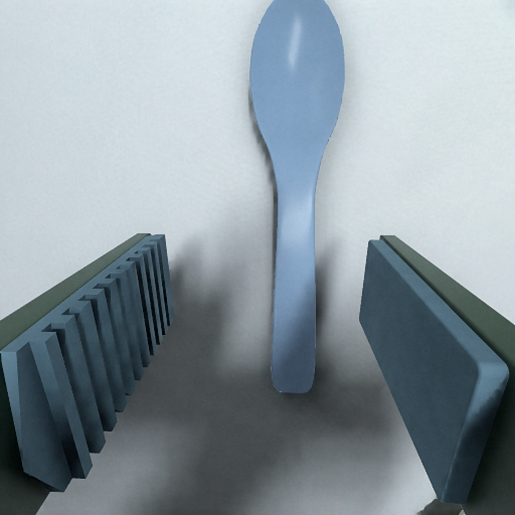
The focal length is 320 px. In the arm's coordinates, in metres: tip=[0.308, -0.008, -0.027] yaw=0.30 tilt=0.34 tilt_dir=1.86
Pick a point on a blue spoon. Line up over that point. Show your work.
Blue spoon: at (309, 28)
Going straight down, the gripper lands at: (267, 268)
Error right in the picture ≈ 0.015 m
Error up in the picture ≈ 0.093 m
Picture right, in the arm's axes = (cos(yaw), sin(yaw)) = (cos(0.30), sin(0.30)) = (0.955, 0.296)
Picture up, in the arm's axes = (-sin(yaw), cos(yaw)) = (-0.296, 0.955)
Move = error right × picture right + error up × picture up = 0.015 × (0.955, 0.296) + 0.093 × (-0.296, 0.955) = (-0.013, 0.093) m
Goal = tip + move = (0.308, -0.008) + (-0.013, 0.093) = (0.295, 0.085) m
Length of the move = √((-0.013)² + 0.093²) = 0.094 m
Lined up before the move (within 0.02 m)? 0.094 ≥ 0.02, so no
